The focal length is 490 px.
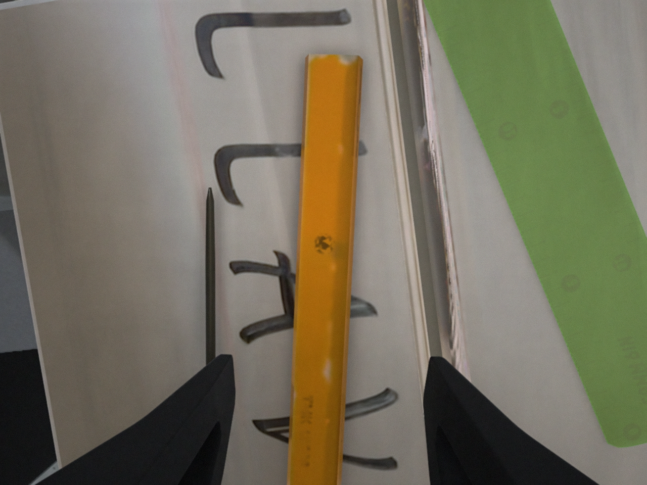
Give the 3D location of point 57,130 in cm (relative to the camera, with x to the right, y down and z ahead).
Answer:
(-8.3, -3.5, 15.5)

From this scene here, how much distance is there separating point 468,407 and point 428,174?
0.089 meters

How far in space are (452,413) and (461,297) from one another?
0.228ft

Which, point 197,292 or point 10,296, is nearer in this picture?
point 197,292

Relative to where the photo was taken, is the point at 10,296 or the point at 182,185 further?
the point at 10,296

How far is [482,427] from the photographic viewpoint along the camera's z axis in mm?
77

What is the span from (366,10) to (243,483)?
0.152 m

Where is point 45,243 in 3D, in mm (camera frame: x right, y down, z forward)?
(-89, 0, 158)

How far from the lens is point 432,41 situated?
0.149m

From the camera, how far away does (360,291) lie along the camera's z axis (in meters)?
0.153

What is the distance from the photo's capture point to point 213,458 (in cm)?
10.1

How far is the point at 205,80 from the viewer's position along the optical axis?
0.497 feet

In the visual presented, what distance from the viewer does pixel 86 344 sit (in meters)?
0.159

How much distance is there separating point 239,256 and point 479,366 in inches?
3.26

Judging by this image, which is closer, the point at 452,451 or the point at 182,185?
the point at 452,451

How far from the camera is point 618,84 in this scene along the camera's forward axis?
14.7 centimetres

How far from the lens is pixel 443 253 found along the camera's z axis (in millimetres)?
157

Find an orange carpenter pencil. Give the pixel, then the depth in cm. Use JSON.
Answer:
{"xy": [320, 437], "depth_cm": 14.9}
